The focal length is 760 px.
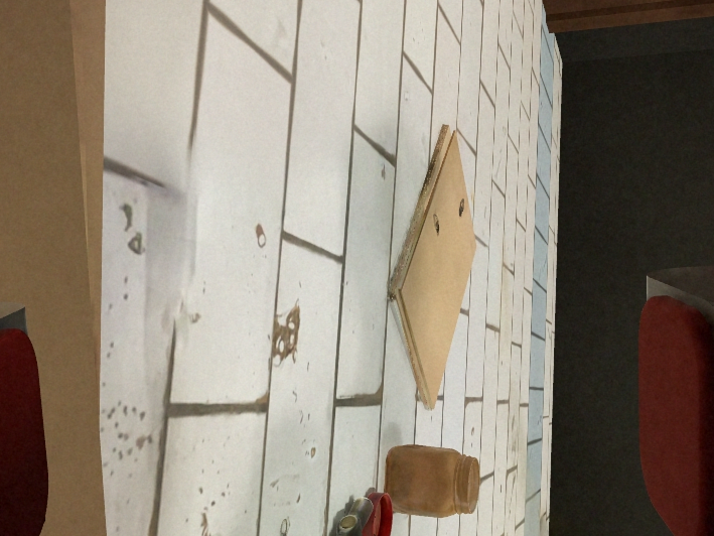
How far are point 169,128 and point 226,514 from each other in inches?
10.46

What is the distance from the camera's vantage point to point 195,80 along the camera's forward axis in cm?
48.8

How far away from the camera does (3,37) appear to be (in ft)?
0.818

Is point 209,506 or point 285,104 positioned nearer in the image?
point 209,506

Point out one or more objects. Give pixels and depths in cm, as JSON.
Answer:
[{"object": "tan board", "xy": [437, 254], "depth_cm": 98.4}, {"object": "orange-brown jar", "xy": [442, 470], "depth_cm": 80.7}]

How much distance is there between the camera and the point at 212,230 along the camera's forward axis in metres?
0.508

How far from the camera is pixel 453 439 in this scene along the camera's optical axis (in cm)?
112.6

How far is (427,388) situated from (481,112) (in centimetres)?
55.1

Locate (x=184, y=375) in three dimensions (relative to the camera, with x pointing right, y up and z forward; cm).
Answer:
(-10.9, -6.8, 47.8)

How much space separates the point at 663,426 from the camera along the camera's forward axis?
0.374 feet

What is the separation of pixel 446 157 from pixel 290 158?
17.64 inches

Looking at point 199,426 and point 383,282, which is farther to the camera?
point 383,282

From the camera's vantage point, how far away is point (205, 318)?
500 millimetres

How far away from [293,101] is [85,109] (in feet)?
1.080

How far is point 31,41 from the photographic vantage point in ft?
0.856

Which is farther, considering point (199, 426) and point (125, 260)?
point (199, 426)

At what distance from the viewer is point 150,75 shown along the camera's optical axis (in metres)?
0.444

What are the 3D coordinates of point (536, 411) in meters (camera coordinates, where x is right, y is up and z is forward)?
(0.454, -0.364, 1.918)
